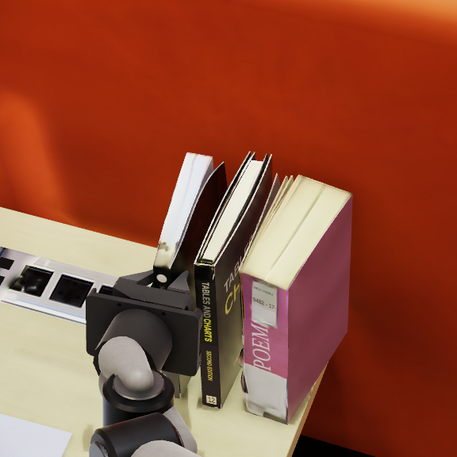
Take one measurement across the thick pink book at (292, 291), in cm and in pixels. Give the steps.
Actual span ~ 24.0 cm
Edges: (288, 423), (297, 175)
Span in the image = sqrt((297 - 288)**2 + (423 - 175)**2) = 248 px
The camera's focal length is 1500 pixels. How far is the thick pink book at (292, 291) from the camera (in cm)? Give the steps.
Depth = focal length * actual span / span in the image = 1500 * 24.0 / 248 = 145.2 cm
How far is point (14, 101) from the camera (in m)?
1.529
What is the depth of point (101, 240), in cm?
161.0
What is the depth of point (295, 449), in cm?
175.2
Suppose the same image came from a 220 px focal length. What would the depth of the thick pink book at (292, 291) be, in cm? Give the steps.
Depth = focal length * actual span / span in the image = 220 * 24.0 / 248 = 21.3 cm
